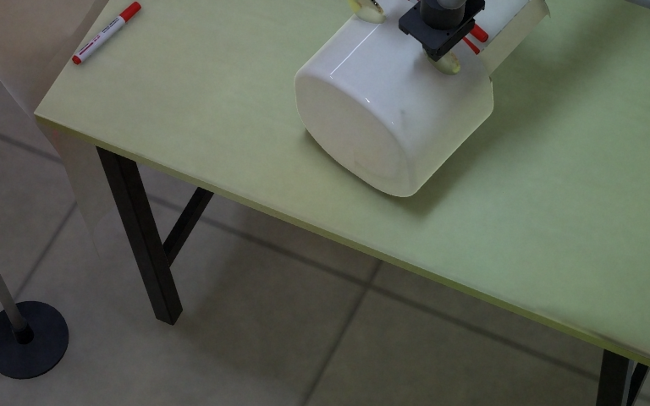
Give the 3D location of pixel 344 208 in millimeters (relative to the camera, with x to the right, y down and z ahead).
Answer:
(29, 8, 2518)

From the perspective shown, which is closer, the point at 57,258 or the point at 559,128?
the point at 559,128

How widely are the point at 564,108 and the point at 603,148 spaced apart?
8.9cm

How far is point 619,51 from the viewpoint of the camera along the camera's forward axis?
2.620 metres

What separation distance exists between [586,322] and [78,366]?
3.904ft

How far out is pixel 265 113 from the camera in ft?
8.566

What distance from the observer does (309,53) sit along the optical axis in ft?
8.728

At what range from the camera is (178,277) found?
333.3 centimetres

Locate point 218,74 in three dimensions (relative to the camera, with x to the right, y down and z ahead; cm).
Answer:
(-16.1, -19.4, 265.3)

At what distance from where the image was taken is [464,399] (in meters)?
3.161

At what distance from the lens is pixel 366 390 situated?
318.5cm

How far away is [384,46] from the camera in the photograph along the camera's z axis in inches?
93.34

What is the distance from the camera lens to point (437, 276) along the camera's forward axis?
96.75 inches

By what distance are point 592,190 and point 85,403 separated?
1.153m

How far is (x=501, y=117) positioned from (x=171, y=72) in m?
0.506

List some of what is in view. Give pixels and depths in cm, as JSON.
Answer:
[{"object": "red capped marker", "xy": [116, 22], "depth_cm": 269.8}]

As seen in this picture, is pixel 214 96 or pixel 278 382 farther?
pixel 278 382

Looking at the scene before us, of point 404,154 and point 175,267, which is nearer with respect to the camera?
point 404,154
